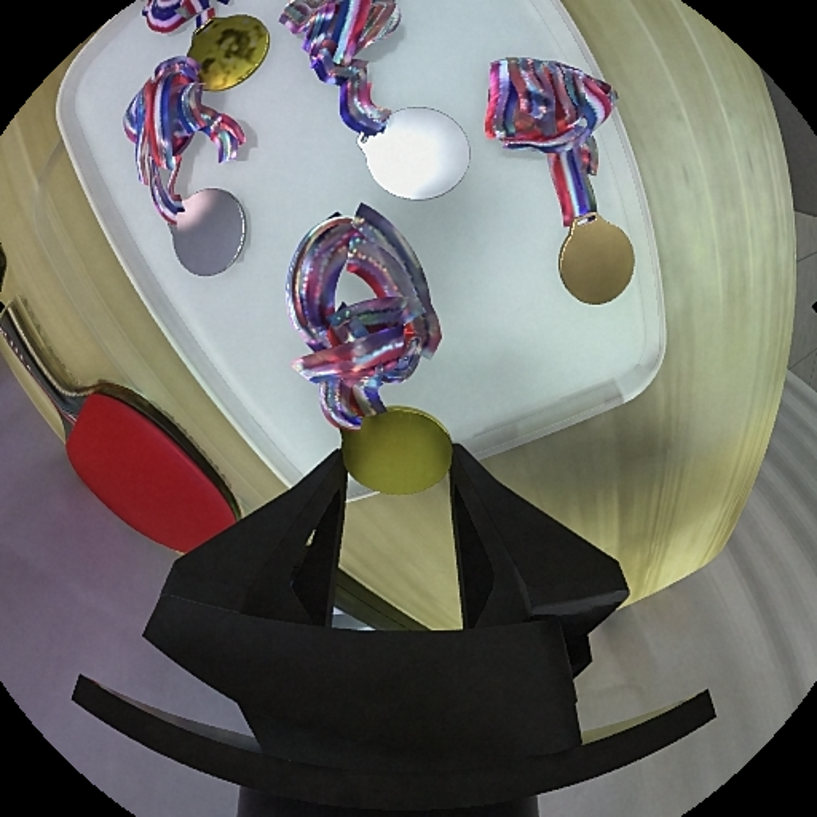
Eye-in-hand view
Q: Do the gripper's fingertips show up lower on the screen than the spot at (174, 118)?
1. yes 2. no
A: 1
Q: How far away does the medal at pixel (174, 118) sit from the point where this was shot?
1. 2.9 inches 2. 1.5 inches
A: 1
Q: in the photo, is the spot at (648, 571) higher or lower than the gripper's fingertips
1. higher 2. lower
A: 2
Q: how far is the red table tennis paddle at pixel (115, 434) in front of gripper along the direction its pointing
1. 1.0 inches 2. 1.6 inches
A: 2
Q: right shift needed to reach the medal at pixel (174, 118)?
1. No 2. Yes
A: 1
